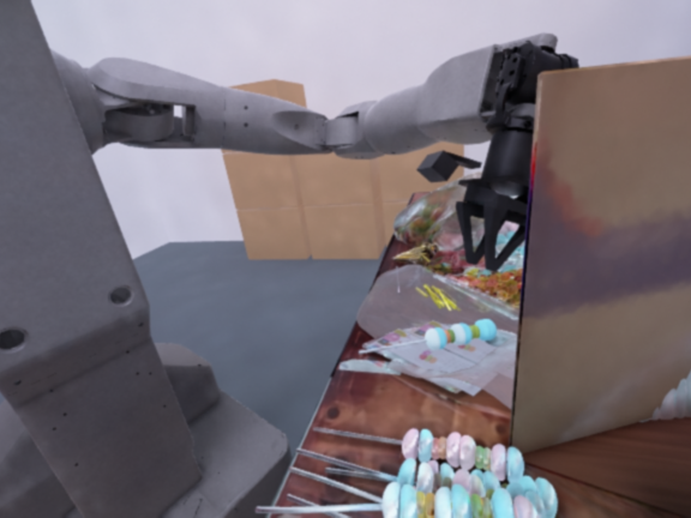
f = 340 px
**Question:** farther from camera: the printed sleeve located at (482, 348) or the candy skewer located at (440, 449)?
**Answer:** The printed sleeve.

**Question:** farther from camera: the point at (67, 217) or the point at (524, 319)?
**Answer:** The point at (67, 217).

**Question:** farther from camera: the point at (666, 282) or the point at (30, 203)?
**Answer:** The point at (30, 203).

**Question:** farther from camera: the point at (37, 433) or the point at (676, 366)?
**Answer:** The point at (37, 433).

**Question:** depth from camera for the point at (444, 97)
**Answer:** 17.5in.

